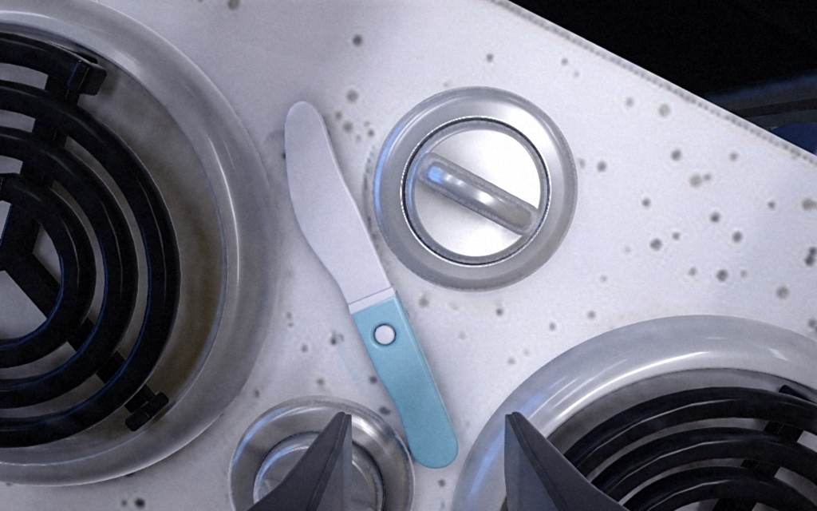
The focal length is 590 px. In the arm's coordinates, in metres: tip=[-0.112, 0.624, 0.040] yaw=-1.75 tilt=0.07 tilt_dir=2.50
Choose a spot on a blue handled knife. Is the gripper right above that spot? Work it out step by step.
Blue handled knife: pixel (406, 374)
Going straight down, the gripper lands at: (427, 341)
Error right in the image ≈ -0.006 m
Error up in the image ≈ -0.008 m
Image right, in the arm's axes = (cos(yaw), sin(yaw)) = (cos(-1.75), sin(-1.75)) = (-0.178, -0.984)
Image up, in the arm's axes = (-sin(yaw), cos(yaw)) = (0.984, -0.178)
Move = error right · image right + error up · image up = -0.006 · (-0.178, -0.984) + (-0.008) · (0.984, -0.178) = (-0.007, 0.007) m
New position = tip + move = (-0.112, 0.624) + (-0.007, 0.007) = (-0.119, 0.631) m
Distance to move = √((-0.007)² + 0.007²) = 0.010 m
Lined up (within 0.02 m)? 0.010 < 0.02, so yes
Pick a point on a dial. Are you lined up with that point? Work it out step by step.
Dial: pixel (455, 204)
Going straight down, the gripper lands at: (427, 341)
Error right in the image ≈ 0.007 m
Error up in the image ≈ 0.040 m
Image right, in the arm's axes = (cos(yaw), sin(yaw)) = (cos(-1.75), sin(-1.75)) = (-0.178, -0.984)
Image up, in the arm's axes = (-sin(yaw), cos(yaw)) = (0.984, -0.178)
Move = error right · image right + error up · image up = 0.007 · (-0.178, -0.984) + 0.040 · (0.984, -0.178) = (0.038, -0.014) m
New position = tip + move = (-0.112, 0.624) + (0.038, -0.014) = (-0.074, 0.610) m
Distance to move = √(0.038² + (-0.014)²) = 0.040 m
Lined up (within 0.02 m)? 0.040 ≥ 0.02, so no
